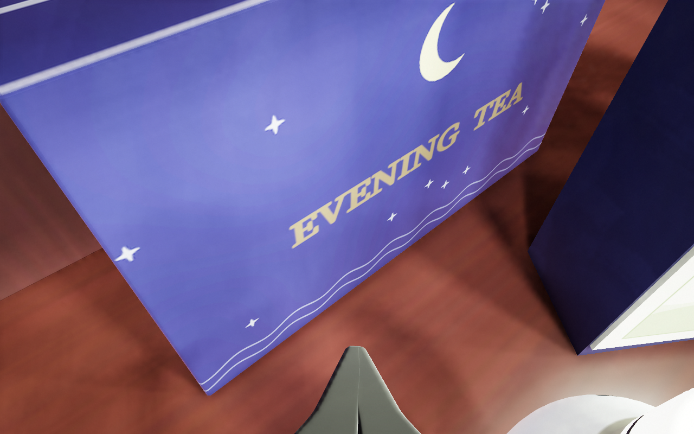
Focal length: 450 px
Operator: Tell me if the spot at (134, 281) is beyond 90 mm from the camera. Reply YES or NO.
Robot: YES.
Operator: is the spot at (217, 91) further away than 200 mm from cam
Reply YES or NO.
Robot: NO.
Operator: how far between the spot at (172, 69) and the spot at (134, 281)
Robot: Roughly 89 mm.
Operator: farther from camera: the spot at (134, 201) or the spot at (109, 409)?
Robot: The spot at (109, 409).
Operator: Give the depth of the spot at (511, 82) relative to the camera.
Robot: Roughly 302 mm.
Operator: Give me the depth of the spot at (98, 227).
Robot: Roughly 153 mm.
